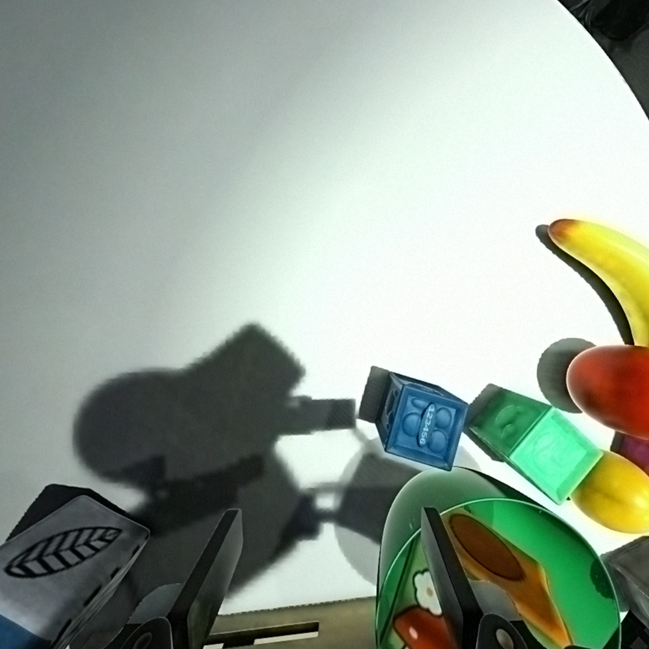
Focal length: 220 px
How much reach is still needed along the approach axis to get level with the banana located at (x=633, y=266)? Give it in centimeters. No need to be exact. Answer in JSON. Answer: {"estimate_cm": 9}
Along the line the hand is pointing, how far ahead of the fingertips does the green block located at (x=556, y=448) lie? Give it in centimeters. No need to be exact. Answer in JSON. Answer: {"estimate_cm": 5}
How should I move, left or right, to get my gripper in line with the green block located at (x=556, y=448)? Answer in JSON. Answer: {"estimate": "right"}
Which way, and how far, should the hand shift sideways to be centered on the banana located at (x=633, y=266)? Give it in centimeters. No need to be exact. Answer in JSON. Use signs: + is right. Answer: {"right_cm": 26}
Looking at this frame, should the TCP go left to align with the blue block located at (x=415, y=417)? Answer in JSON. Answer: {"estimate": false}
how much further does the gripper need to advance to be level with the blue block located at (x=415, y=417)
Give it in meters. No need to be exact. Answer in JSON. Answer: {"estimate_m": 0.05}
